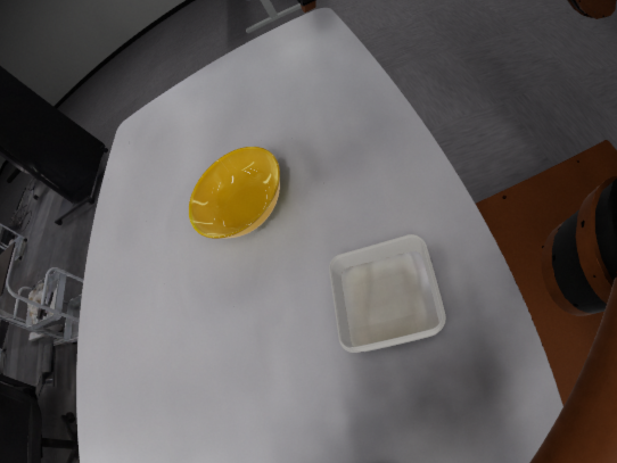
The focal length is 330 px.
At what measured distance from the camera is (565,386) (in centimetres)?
53.6

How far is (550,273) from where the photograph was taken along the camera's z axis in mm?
168

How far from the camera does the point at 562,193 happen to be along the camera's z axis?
0.725m

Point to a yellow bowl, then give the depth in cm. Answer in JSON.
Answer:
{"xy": [255, 171], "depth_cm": 49.4}

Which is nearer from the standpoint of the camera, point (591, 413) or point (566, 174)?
point (591, 413)

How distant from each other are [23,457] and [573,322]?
185.4 centimetres

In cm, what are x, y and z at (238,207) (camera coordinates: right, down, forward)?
(-10.4, -3.5, 48.5)

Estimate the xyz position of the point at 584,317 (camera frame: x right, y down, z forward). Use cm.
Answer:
(65.3, 20.5, 58.0)

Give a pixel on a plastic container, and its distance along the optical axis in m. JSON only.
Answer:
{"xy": [368, 256], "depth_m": 0.334}

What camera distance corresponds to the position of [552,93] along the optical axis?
118.8 cm

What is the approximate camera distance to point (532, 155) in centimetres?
111.9

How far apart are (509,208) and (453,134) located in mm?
645

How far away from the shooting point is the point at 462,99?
1.371 metres

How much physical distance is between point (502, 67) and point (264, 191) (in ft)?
5.211

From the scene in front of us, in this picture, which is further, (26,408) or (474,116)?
(474,116)

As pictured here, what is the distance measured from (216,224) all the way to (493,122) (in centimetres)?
131.4

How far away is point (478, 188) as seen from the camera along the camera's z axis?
1158 millimetres

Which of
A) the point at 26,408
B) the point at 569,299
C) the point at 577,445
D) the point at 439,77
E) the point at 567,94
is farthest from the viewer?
the point at 439,77

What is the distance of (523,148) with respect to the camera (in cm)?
114.7
